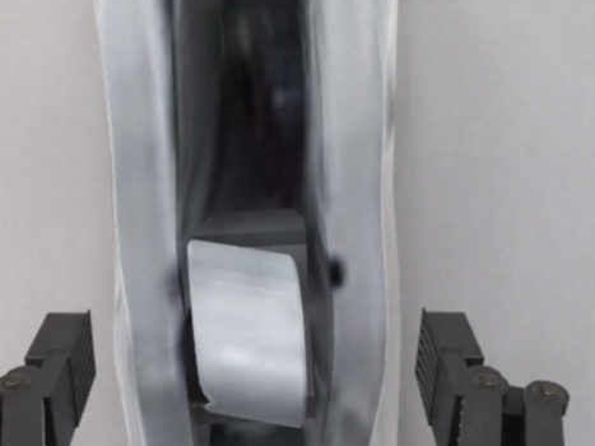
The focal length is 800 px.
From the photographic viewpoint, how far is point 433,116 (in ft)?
0.787

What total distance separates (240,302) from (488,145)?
0.379 ft

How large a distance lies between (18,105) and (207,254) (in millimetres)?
107

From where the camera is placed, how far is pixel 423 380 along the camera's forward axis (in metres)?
0.166

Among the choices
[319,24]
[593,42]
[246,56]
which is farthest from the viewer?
[593,42]

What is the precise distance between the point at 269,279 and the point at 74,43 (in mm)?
116

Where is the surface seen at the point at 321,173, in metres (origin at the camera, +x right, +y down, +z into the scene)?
(0.005, -0.010, 0.164)

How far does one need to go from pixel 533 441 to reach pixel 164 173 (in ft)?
0.275

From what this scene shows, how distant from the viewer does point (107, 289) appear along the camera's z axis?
244mm

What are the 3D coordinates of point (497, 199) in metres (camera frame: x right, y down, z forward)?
(0.060, -0.007, 0.244)

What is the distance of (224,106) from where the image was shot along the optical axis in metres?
0.211

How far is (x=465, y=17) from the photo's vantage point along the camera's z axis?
236mm

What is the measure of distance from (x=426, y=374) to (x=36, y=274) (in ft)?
0.437

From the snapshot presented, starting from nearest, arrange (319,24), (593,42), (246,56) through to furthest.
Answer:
1. (319,24)
2. (246,56)
3. (593,42)

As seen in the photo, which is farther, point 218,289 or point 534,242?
point 534,242

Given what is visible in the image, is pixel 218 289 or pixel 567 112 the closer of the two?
pixel 218 289

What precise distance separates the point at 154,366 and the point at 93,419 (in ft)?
0.299

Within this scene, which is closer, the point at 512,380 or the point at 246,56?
the point at 246,56

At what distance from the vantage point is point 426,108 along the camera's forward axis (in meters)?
0.239

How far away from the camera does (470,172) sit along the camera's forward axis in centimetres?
24.2

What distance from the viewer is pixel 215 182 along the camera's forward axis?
210mm

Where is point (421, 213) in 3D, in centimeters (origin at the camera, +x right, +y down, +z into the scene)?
(3.7, -0.3, 24.4)

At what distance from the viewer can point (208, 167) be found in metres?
0.193
